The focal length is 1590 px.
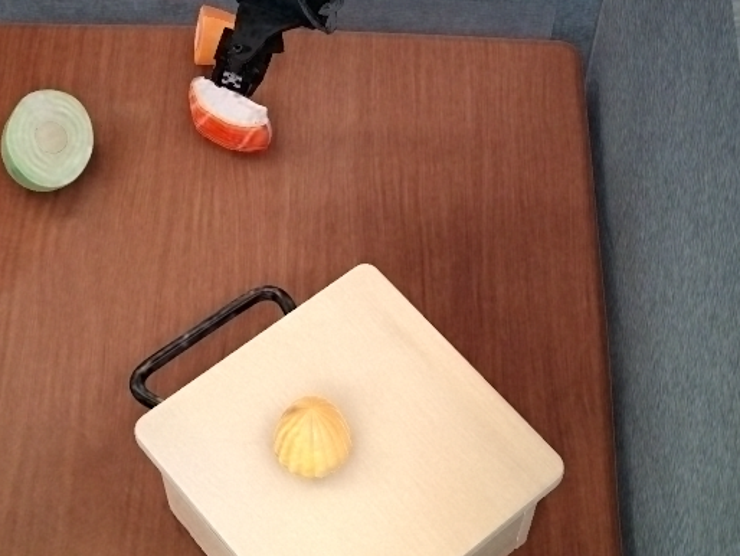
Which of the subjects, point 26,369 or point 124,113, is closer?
point 26,369

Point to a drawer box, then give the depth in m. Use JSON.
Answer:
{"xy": [458, 464], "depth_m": 0.744}

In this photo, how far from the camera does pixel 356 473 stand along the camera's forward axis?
74.1 cm

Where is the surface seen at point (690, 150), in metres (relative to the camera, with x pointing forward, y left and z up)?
(0.729, -0.147, 0.059)

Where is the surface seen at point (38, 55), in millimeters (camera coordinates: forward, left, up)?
(986, 206, 138)

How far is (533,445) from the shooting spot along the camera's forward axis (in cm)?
75.0

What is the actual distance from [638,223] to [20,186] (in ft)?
1.182

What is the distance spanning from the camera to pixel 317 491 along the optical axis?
735 mm

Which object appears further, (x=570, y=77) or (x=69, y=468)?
(x=570, y=77)

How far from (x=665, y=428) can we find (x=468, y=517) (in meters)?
0.113

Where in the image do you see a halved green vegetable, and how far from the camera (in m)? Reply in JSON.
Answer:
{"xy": [29, 149], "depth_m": 0.907}

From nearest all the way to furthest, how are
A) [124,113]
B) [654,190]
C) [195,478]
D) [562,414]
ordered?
[195,478]
[654,190]
[562,414]
[124,113]

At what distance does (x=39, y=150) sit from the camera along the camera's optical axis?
910mm

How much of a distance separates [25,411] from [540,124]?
35.1 cm

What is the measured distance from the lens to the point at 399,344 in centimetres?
77.5

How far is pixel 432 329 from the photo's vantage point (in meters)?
0.780

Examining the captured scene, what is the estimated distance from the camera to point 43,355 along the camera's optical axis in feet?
2.892

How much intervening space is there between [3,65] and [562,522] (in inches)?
17.38

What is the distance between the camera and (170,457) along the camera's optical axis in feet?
2.436
